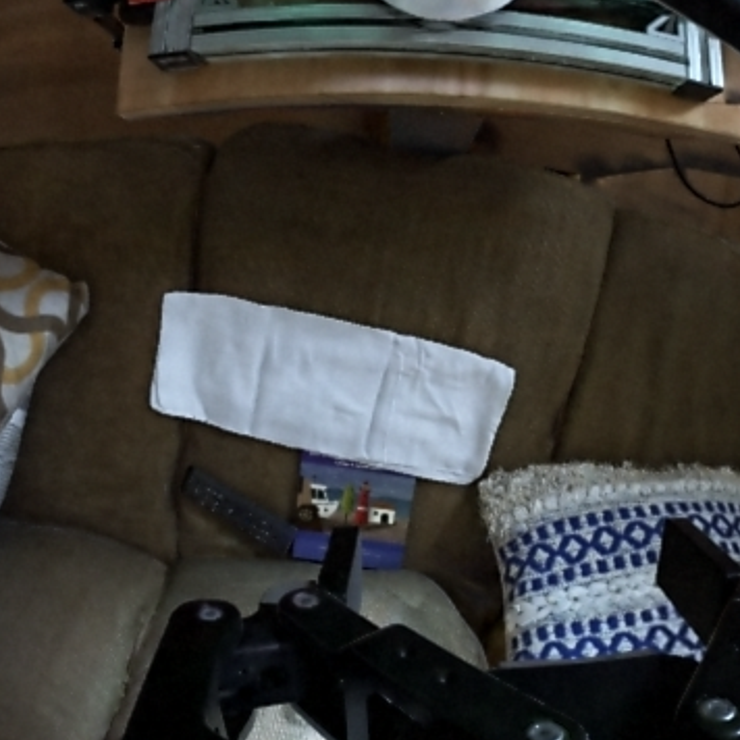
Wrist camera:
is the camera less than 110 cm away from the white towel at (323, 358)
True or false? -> True
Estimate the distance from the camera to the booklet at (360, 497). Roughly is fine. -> 78 cm
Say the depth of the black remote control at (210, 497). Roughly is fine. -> 79 cm
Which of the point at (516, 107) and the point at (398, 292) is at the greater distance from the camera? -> The point at (398, 292)
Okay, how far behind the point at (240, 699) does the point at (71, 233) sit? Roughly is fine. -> 64 cm
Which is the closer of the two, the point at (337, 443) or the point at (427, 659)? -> The point at (427, 659)
